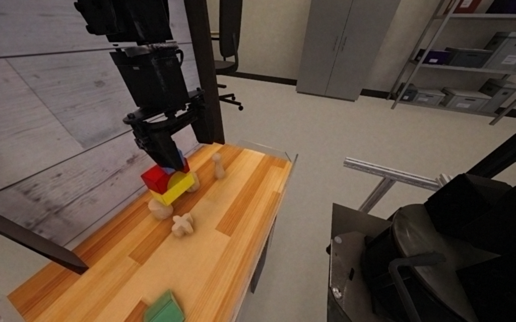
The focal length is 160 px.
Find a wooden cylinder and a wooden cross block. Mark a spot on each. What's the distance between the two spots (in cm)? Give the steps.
Wooden cylinder: pixel (163, 212), depth ≈ 25.8 cm
Wooden cross block: pixel (178, 231), depth ≈ 23.6 cm
Gap across the image ≈ 4.2 cm
Depth gap = 25.8 − 23.6 = 2.2 cm
Straight-line distance = √(gap across the image² + depth gap²) = √(4.2² + 2.2²) = 4.7 cm
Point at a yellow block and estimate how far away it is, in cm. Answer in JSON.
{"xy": [177, 183], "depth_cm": 25.5}
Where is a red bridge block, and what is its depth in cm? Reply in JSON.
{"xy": [160, 182], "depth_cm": 22.6}
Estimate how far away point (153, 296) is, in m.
0.192
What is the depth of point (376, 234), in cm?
23.5
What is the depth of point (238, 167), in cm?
37.3
